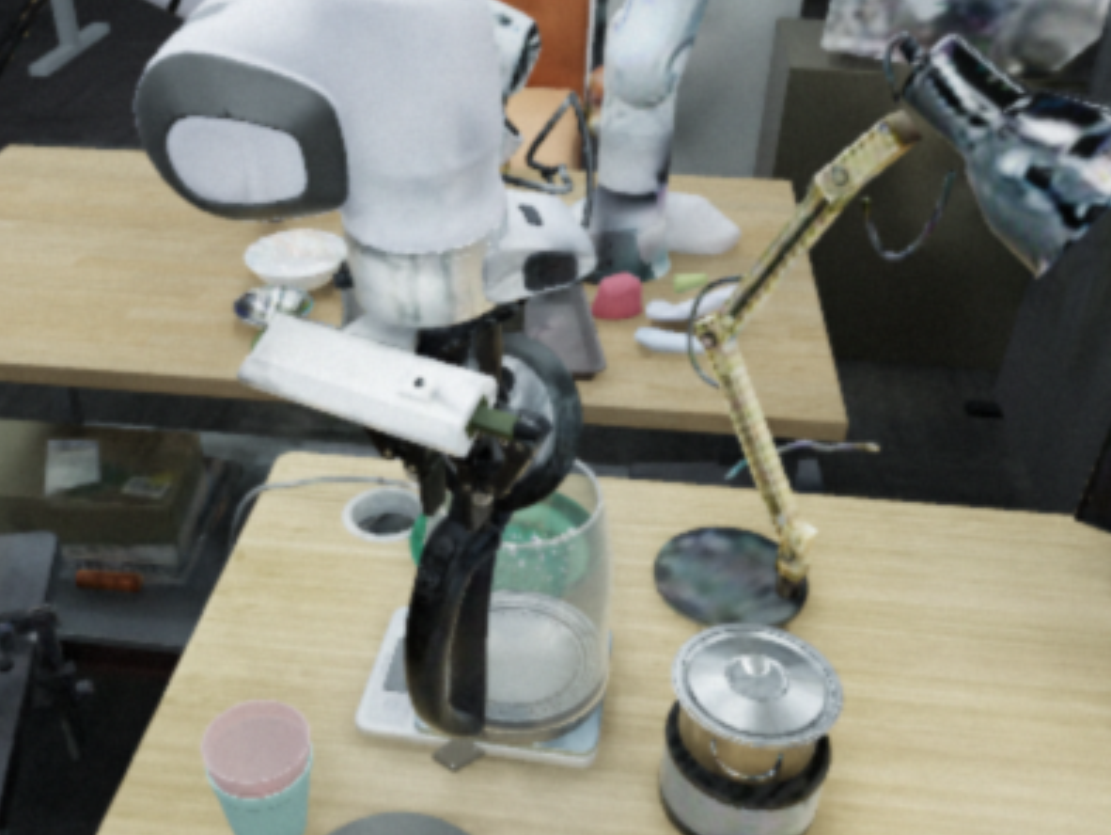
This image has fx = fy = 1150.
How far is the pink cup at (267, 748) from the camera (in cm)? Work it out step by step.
True size ≈ 7.9 cm
Edges: (200, 748), (309, 748)
Apparent size = 309 − 200 = 109 px
Depth = focal length × true size / apparent size = 1150 × 7.9 / 109 = 83.3 cm
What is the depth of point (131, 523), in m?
2.042
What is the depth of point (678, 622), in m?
1.068
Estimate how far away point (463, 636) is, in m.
0.857
